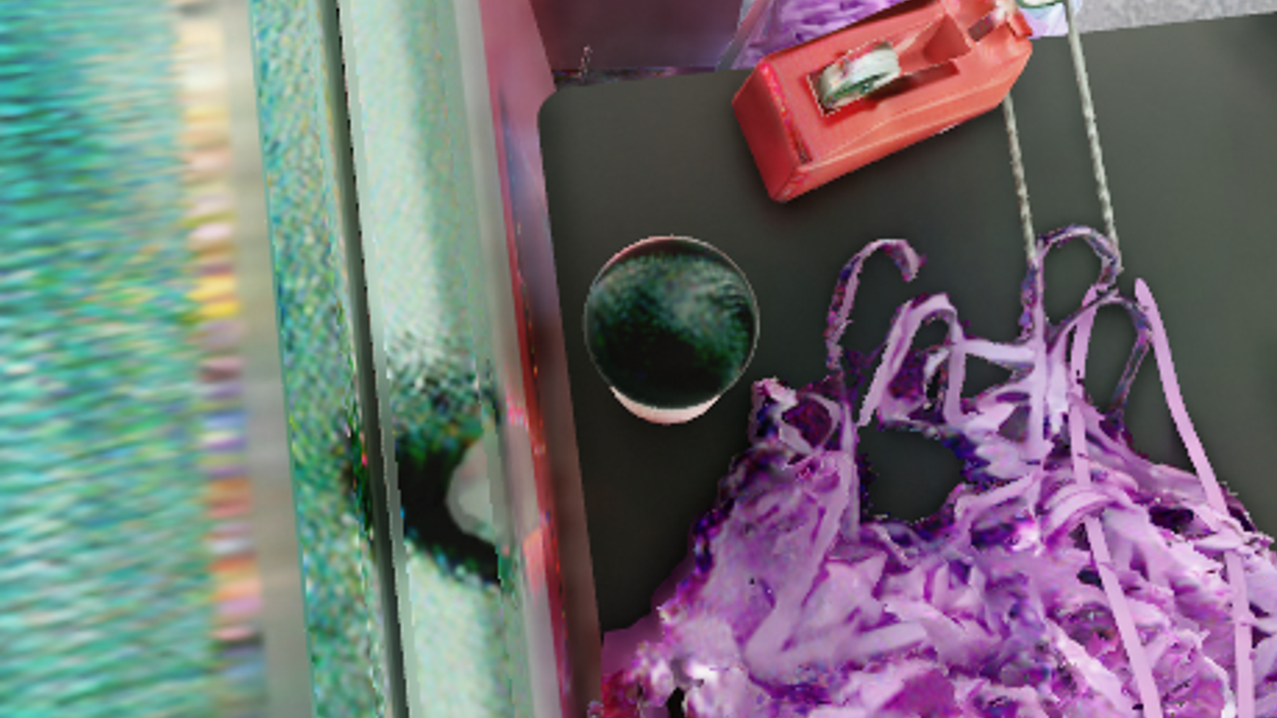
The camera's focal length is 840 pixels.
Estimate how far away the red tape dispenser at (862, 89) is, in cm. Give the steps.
Real size ≈ 15.6 cm
Edge pixels: (746, 141), (1026, 17)
Apparent size = sqrt((1026 - 746)^2 + (141 - 17)^2) = 306 px
Depth = focal length * real size / apparent size = 840 * 15.6 / 306 = 42.8 cm
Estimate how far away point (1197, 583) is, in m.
0.437
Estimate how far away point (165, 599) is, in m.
0.289
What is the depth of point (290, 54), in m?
0.302
